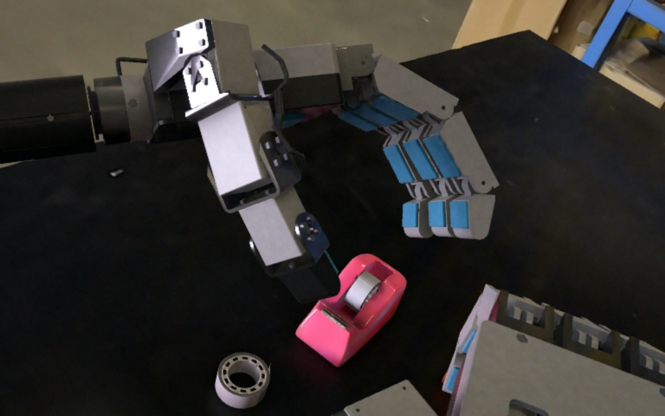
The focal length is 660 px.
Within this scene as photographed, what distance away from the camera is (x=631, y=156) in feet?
3.21

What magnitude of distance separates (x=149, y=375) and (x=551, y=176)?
0.59 metres

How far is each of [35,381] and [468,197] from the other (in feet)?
1.11

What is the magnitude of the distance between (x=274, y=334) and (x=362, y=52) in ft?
0.88

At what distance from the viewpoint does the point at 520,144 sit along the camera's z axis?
0.92 m

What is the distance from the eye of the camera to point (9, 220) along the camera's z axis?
1.936 feet

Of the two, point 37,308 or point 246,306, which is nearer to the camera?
point 37,308

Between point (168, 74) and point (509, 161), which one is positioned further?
point (509, 161)

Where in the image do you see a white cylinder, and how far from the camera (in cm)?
[364, 280], 57.7 cm

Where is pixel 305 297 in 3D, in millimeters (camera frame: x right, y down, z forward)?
(-15, 50, 369)

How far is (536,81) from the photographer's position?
109.0cm

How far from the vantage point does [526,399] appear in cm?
26.3

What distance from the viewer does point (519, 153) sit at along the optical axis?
2.959 ft

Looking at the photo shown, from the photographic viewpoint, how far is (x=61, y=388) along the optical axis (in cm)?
48.4

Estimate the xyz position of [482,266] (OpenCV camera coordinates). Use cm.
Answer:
(16.1, 6.3, 70.6)

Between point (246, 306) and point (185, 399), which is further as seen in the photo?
point (246, 306)

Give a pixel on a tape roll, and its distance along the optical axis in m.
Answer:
(227,369), 0.512 m

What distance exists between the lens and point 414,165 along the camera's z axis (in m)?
0.49

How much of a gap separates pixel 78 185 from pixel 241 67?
35.9 centimetres
